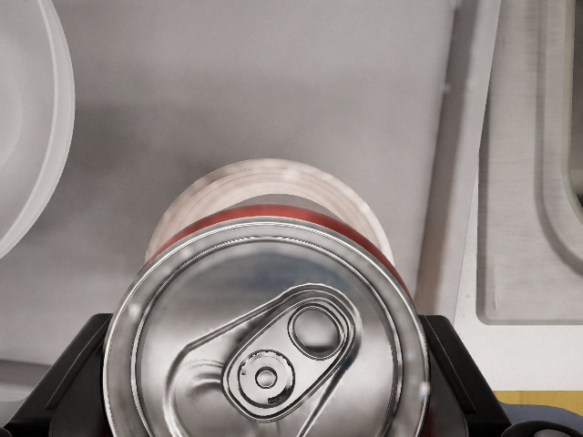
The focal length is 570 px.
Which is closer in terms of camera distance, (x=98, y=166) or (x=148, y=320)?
(x=148, y=320)

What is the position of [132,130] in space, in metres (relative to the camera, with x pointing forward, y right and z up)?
(0.321, -0.089, 0.049)

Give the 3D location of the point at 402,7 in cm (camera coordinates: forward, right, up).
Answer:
(31.7, 6.1, 11.7)

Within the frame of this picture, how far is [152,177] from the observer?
0.323 meters

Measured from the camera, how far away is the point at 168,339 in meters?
0.096

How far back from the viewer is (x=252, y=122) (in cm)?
32.1

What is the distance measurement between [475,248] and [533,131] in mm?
73

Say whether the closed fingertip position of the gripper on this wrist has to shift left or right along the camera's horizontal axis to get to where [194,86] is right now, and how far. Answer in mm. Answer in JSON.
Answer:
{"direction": "left", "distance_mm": 50}

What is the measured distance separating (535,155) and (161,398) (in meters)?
0.284

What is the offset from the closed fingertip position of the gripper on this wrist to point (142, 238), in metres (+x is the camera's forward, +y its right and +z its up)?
(0.209, -0.080, 0.017)

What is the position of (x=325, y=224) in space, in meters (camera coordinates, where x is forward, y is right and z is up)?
(0.099, 0.006, -0.001)

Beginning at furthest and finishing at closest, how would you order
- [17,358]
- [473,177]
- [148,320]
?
1. [17,358]
2. [473,177]
3. [148,320]

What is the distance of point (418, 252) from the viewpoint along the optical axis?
0.326 m

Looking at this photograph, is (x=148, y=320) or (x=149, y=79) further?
(x=149, y=79)

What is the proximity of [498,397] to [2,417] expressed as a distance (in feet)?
4.164

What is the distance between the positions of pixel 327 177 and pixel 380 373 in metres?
0.115

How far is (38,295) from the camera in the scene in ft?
1.073

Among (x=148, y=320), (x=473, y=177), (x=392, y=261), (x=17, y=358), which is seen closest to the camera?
(x=148, y=320)

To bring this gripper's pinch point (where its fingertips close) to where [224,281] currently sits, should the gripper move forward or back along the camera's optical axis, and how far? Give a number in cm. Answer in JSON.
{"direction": "back", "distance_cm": 2.1}

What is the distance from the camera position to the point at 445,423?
84 millimetres

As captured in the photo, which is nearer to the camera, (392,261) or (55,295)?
(392,261)

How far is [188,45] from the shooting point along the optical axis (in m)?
0.318

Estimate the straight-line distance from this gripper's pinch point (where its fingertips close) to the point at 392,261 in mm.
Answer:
100

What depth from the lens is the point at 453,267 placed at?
311 millimetres

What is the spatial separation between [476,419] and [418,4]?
0.286 m

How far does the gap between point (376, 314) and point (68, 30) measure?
0.287 meters

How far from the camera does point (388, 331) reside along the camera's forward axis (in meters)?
0.097
